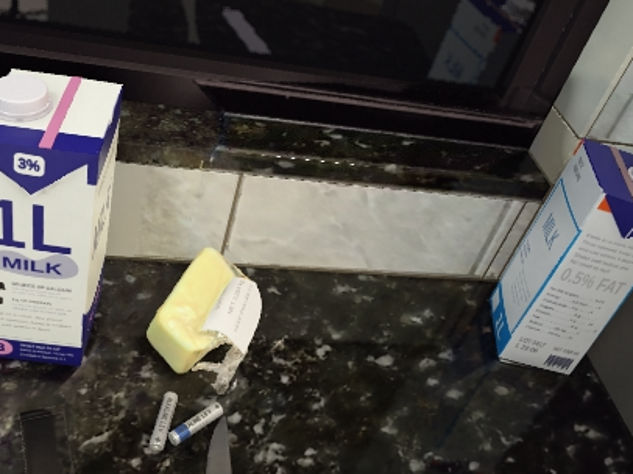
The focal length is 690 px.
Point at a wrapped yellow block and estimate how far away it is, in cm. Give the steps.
Pixel: (219, 306)
Opposite edges: (178, 374), (239, 270)
Size in pixels = √((239 − 178)² + (374 − 270)²) = 121 px
True size ≈ 9.5 cm
Depth = focal length × true size ÷ size in pixels = 690 × 9.5 ÷ 121 = 54.2 cm
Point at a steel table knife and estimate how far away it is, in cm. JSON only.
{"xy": [220, 462], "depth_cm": 49.1}
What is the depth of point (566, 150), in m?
0.633
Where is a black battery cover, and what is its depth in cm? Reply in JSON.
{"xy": [44, 454], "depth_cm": 46.5}
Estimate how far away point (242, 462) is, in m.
0.498
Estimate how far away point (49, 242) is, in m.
0.448
